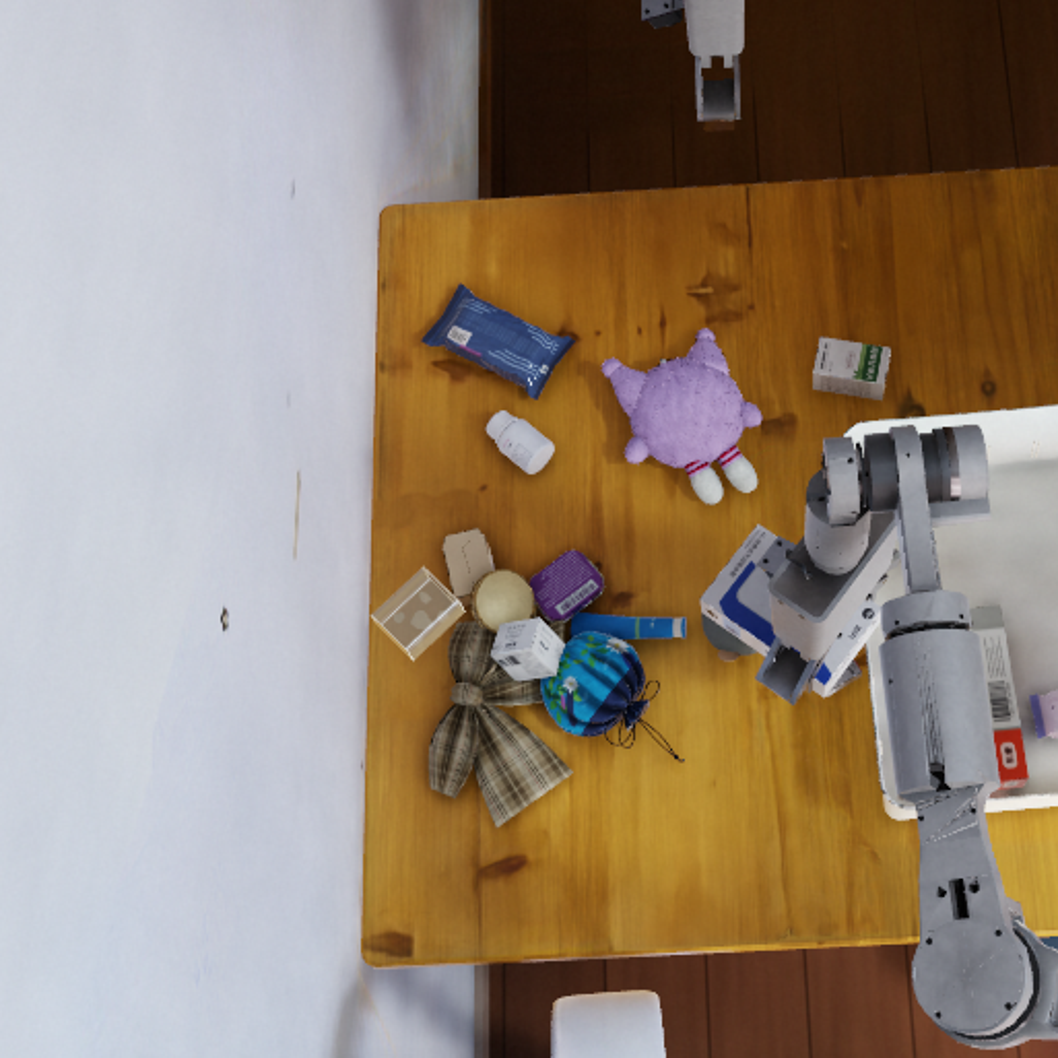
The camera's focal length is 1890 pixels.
the clear plastic box at (x=417, y=597) span across	6 cm.
